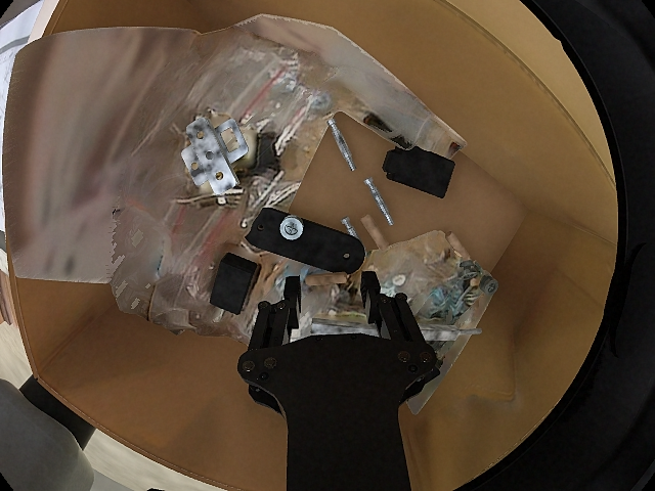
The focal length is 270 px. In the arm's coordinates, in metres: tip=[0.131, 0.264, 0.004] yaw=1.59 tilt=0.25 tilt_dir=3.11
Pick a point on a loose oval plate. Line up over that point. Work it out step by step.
Loose oval plate: at (313, 248)
Going straight down, the gripper lands at: (329, 269)
Gap right in the image ≈ -0.011 m
Gap up in the image ≈ 0.016 m
Image right, in the arm's axes = (cos(yaw), sin(yaw)) = (cos(1.59), sin(1.59)) = (-0.019, 1.000)
Image up, in the arm's axes = (-sin(yaw), cos(yaw)) = (-1.000, -0.019)
Move = gap right × image right + gap up × image up = -0.011 × (-0.019, 1.000) + 0.016 × (-1.000, -0.019) = (-0.016, -0.011) m
New position = tip + move = (0.131, 0.264) + (-0.016, -0.011) = (0.115, 0.253) m
Length of the move = √((-0.016)² + (-0.011)²) = 0.019 m
Lined up already (within 0.02 m)? 0.019 < 0.02, so yes
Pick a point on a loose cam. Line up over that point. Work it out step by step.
Loose cam: at (292, 221)
Going straight down, the gripper lands at: (329, 269)
Gap right in the image ≈ -0.022 m
Gap up in the image ≈ 0.038 m
Image right, in the arm's axes = (cos(yaw), sin(yaw)) = (cos(1.59), sin(1.59)) = (-0.019, 1.000)
Image up, in the arm's axes = (-sin(yaw), cos(yaw)) = (-1.000, -0.019)
Move = gap right × image right + gap up × image up = -0.022 × (-0.019, 1.000) + 0.038 × (-1.000, -0.019) = (-0.038, -0.023) m
New position = tip + move = (0.131, 0.264) + (-0.038, -0.023) = (0.093, 0.241) m
Length of the move = √((-0.038)² + (-0.023)²) = 0.044 m
Lined up already (within 0.02 m)? 0.044 ≥ 0.02, so no
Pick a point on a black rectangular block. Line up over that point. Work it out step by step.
Black rectangular block: at (407, 173)
Going straight down, the gripper lands at: (329, 269)
Gap right in the image ≈ 0.054 m
Gap up in the image ≈ 0.067 m
Image right, in the arm's axes = (cos(yaw), sin(yaw)) = (cos(1.59), sin(1.59)) = (-0.019, 1.000)
Image up, in the arm's axes = (-sin(yaw), cos(yaw)) = (-1.000, -0.019)
Move = gap right × image right + gap up × image up = 0.054 × (-0.019, 1.000) + 0.067 × (-1.000, -0.019) = (-0.068, 0.053) m
New position = tip + move = (0.131, 0.264) + (-0.068, 0.053) = (0.063, 0.317) m
Length of the move = √((-0.068)² + 0.053²) = 0.086 m
Lined up already (within 0.02 m)? 0.086 ≥ 0.02, so no
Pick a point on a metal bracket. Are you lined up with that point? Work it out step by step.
Metal bracket: at (201, 149)
Going straight down, the gripper lands at: (329, 269)
Gap right in the image ≈ -0.073 m
Gap up in the image ≈ 0.089 m
Image right, in the arm's axes = (cos(yaw), sin(yaw)) = (cos(1.59), sin(1.59)) = (-0.019, 1.000)
Image up, in the arm's axes = (-sin(yaw), cos(yaw)) = (-1.000, -0.019)
Move = gap right × image right + gap up × image up = -0.073 × (-0.019, 1.000) + 0.089 × (-1.000, -0.019) = (-0.088, -0.075) m
New position = tip + move = (0.131, 0.264) + (-0.088, -0.075) = (0.043, 0.189) m
Length of the move = √((-0.088)² + (-0.075)²) = 0.116 m
Lined up (within 0.02 m)? 0.116 ≥ 0.02, so no
